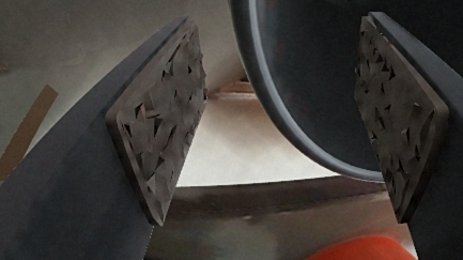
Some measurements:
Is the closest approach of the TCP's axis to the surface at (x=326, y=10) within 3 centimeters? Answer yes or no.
No
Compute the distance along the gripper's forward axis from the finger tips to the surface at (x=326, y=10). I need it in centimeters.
24.9 centimeters
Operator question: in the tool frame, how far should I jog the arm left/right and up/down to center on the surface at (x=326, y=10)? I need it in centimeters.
4.8 centimeters to the right, 4.9 centimeters down
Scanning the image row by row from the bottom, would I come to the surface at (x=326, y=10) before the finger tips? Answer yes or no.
No
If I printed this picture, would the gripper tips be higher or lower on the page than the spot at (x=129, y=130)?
Higher
